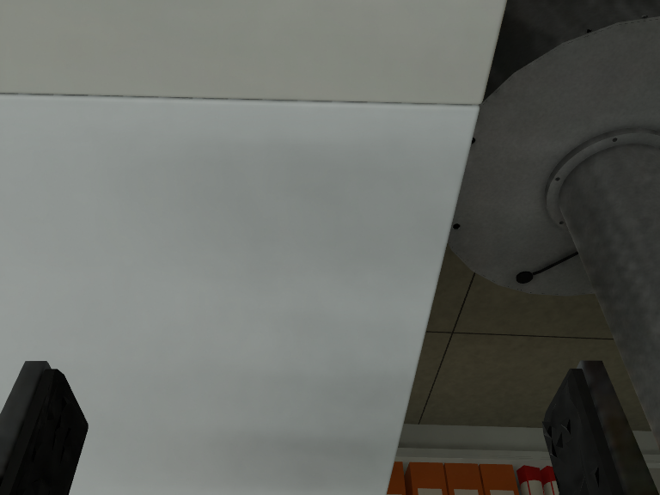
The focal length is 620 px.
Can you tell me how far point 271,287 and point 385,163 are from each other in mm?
75

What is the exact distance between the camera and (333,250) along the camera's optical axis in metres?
0.24

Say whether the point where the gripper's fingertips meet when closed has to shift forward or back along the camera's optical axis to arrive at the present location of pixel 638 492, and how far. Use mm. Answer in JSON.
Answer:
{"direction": "back", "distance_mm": 25}

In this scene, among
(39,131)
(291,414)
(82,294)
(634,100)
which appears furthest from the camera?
(634,100)

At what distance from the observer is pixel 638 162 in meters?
0.81

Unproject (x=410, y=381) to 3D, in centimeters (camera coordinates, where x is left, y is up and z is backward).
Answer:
(-3.9, -6.5, -30.2)

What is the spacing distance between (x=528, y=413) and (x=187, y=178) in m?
1.89

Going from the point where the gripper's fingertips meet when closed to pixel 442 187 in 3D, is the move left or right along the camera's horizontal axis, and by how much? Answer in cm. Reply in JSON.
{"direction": "right", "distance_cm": 4.2}

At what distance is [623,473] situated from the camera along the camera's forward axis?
10.1 centimetres

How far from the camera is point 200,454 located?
352mm

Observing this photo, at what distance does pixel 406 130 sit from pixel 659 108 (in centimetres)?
75.6

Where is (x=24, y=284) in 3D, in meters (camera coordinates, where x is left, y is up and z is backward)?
(0.122, -0.015, -0.248)

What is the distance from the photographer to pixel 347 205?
22.1 cm

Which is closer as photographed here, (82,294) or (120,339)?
(82,294)

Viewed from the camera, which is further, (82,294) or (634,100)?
(634,100)

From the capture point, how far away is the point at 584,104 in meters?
0.81

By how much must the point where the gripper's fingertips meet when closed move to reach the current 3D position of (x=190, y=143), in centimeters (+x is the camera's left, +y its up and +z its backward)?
(4.2, 6.3, -7.7)

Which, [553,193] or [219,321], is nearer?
[219,321]

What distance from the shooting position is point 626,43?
0.75 m

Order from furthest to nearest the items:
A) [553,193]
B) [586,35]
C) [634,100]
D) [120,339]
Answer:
[553,193], [634,100], [586,35], [120,339]

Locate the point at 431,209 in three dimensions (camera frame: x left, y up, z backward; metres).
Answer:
(-0.036, 0.014, -0.222)

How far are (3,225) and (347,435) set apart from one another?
204 mm

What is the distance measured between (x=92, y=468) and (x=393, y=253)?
24.2cm

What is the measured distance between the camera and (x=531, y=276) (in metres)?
1.04

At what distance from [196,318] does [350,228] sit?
8.3cm

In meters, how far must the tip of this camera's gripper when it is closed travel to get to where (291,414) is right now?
0.21

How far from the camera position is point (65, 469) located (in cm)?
11.9
